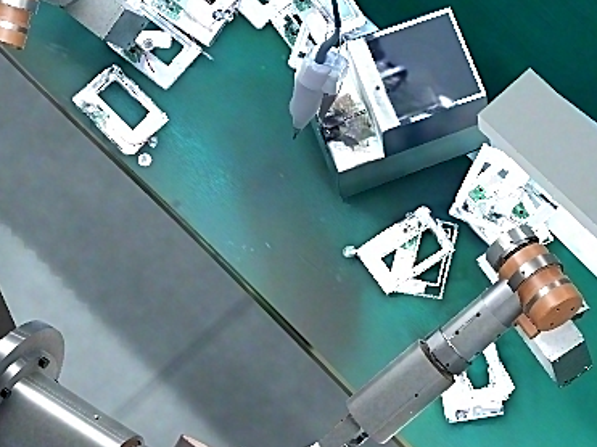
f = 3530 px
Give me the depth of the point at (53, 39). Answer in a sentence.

It's 14ft away.

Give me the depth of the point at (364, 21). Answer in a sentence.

It's 13ft away.

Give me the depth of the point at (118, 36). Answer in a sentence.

It's 13ft away.

